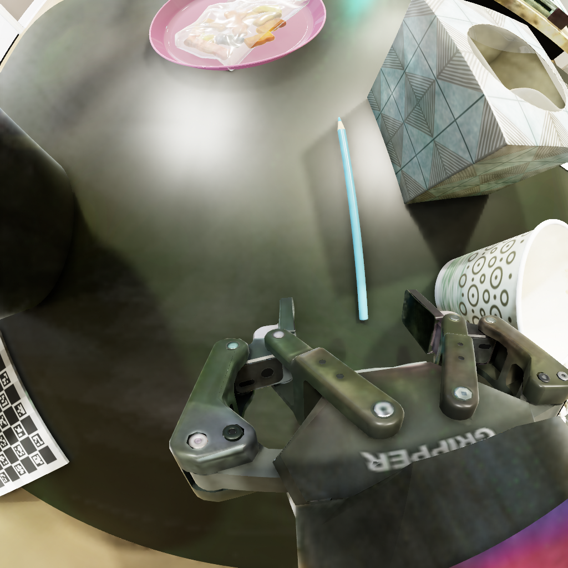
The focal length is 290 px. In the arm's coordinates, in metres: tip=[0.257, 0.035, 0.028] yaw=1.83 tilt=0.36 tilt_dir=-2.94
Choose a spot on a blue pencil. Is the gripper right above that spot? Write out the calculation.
Blue pencil: pixel (358, 260)
Spot straight below the gripper: (330, 299)
Gap right in the image ≈ 0.022 m
Gap up in the image ≈ 0.029 m
Image right, in the arm's axes = (cos(yaw), sin(yaw)) = (cos(1.83), sin(1.83)) = (-0.256, 0.967)
Image up, in the arm's axes = (-sin(yaw), cos(yaw)) = (-0.967, -0.256)
Move = gap right · image right + gap up · image up = 0.022 · (-0.256, 0.967) + 0.029 · (-0.967, -0.256) = (-0.034, 0.014) m
Goal = tip + move = (0.257, 0.035) + (-0.034, 0.014) = (0.223, 0.049) m
Distance to move = √((-0.034)² + 0.014²) = 0.037 m
Lined up (within 0.02 m)? 0.037 ≥ 0.02, so no
